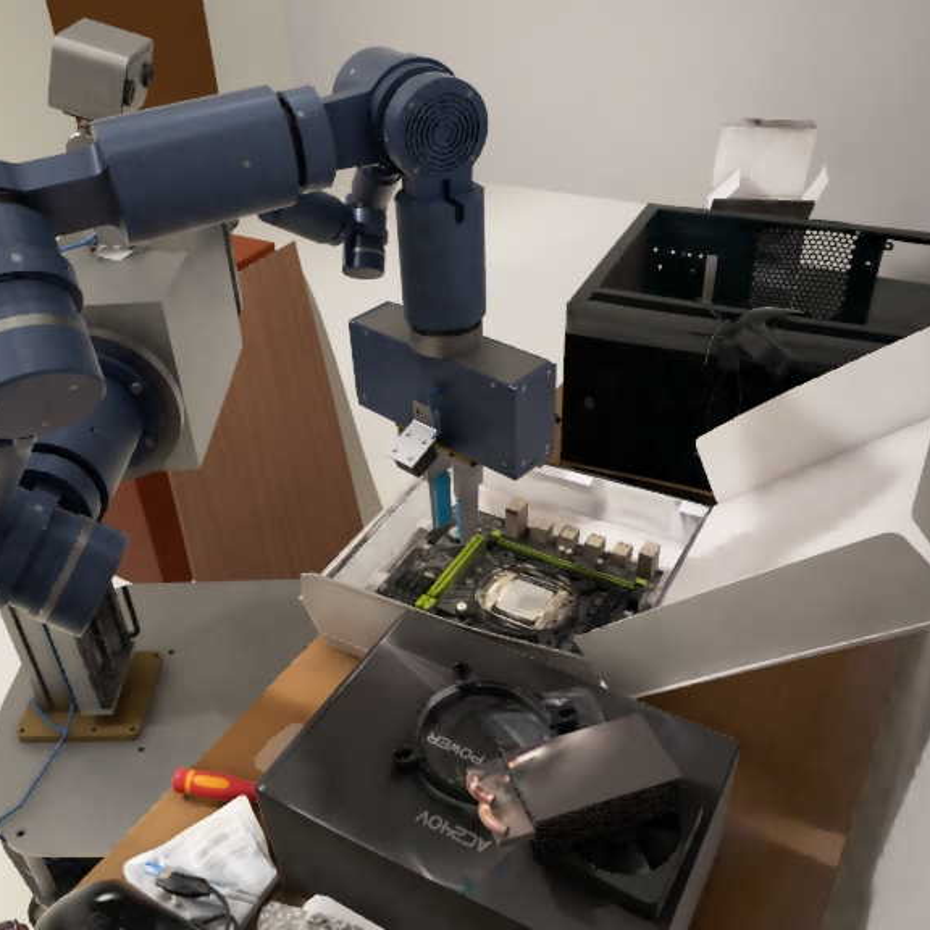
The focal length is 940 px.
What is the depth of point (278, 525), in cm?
209.1
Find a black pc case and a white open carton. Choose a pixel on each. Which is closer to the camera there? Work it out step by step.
Black pc case: pixel (687, 354), depth: about 84.4 cm
White open carton: pixel (759, 183), depth: about 119.8 cm
Comparison: 84.4 < 119.8
Closer: black pc case
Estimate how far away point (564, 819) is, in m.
0.492
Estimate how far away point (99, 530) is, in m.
0.776
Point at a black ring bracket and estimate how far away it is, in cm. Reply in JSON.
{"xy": [556, 717], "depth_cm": 57.7}
